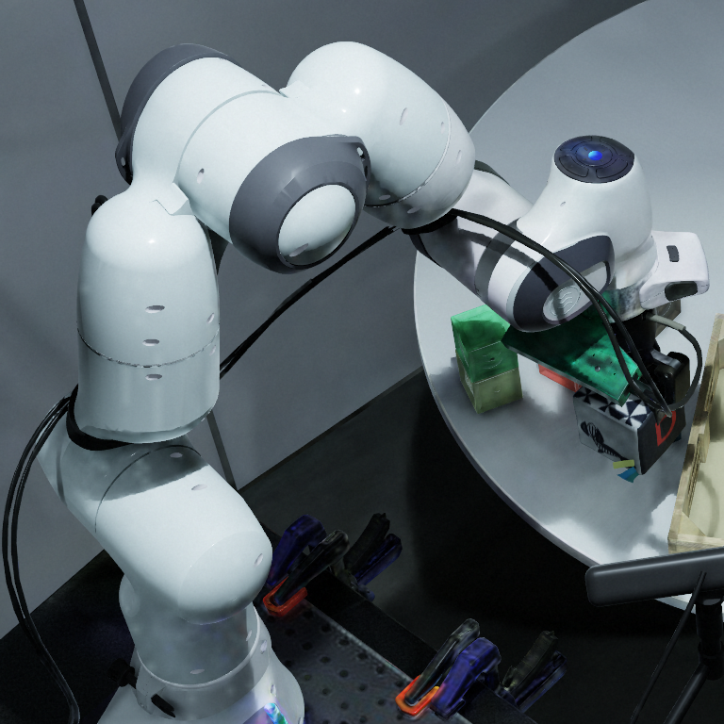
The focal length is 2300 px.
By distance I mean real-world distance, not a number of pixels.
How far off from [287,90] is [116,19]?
102.8cm

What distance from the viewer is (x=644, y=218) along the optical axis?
2.03 metres

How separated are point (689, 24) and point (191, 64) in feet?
4.03

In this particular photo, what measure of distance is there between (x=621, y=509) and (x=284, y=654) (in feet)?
1.28

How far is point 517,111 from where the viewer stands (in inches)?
109.13

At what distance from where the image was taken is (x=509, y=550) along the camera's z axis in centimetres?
326.4

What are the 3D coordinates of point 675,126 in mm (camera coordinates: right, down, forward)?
(371, -278, 2716)

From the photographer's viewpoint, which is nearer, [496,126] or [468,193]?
[468,193]

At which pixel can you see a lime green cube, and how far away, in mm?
(501, 386), 2462 mm

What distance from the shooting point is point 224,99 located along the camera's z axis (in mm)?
1695

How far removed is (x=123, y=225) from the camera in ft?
5.55

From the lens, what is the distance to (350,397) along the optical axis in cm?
342.9

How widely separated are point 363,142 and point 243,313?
4.841 feet

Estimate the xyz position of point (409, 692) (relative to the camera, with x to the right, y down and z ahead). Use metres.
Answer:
(0.045, 0.311, 2.163)

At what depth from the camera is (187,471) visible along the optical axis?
185.2 cm

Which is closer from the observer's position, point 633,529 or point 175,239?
point 175,239

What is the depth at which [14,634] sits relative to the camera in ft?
7.61

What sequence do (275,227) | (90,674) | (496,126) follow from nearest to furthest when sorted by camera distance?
(275,227)
(90,674)
(496,126)
